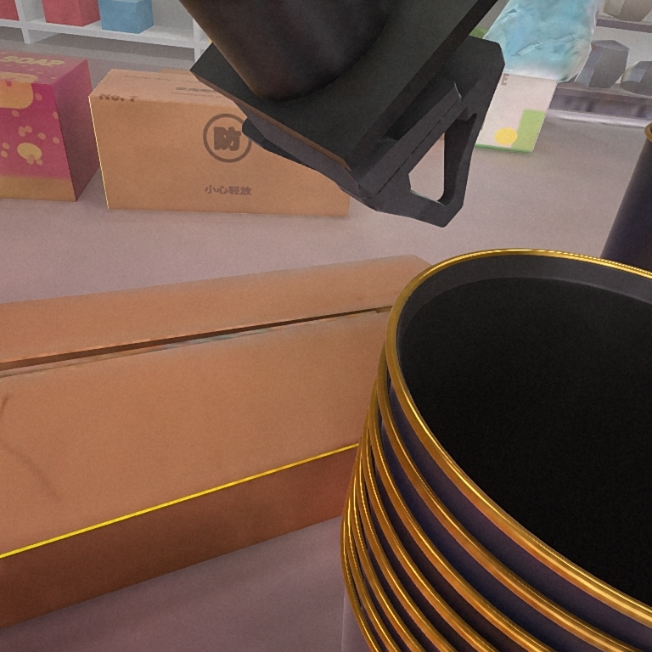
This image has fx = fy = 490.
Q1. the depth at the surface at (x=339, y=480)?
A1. 584 mm

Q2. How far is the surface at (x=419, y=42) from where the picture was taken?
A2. 138 mm

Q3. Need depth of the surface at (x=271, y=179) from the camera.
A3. 1258 mm

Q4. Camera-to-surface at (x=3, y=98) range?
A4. 1088 mm

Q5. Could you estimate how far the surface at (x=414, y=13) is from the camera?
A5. 143 mm

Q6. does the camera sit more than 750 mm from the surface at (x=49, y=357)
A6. no

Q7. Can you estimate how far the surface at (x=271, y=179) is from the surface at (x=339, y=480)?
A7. 892 mm

